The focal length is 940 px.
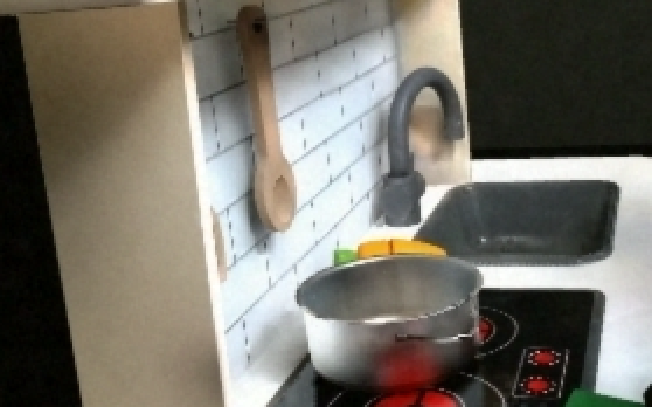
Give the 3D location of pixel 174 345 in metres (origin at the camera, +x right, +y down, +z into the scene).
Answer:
(-0.074, 0.069, 0.474)

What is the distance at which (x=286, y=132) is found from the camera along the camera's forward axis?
0.715 m

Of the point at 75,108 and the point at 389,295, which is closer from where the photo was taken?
the point at 75,108

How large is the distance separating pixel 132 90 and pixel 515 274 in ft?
1.345

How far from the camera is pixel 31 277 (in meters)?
1.586

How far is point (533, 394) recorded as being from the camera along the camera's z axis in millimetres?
555

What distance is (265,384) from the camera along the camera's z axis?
62.0 cm

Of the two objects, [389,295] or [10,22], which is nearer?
[389,295]

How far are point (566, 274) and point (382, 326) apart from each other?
0.788 feet

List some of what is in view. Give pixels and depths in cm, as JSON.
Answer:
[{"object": "wooden spoon", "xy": [283, 190], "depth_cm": 65.1}, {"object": "pot", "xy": [365, 340], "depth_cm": 56.3}, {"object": "tap spout", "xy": [400, 139], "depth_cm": 89.0}]

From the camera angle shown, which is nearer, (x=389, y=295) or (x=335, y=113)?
(x=389, y=295)

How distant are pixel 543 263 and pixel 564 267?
18 millimetres

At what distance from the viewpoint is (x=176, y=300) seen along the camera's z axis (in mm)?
465

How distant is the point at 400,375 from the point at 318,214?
239 mm

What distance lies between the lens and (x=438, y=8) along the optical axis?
3.209ft

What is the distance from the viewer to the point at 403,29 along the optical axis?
99.7cm

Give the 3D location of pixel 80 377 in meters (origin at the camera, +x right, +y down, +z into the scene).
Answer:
(-0.125, 0.089, 0.498)

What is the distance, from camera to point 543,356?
0.600m
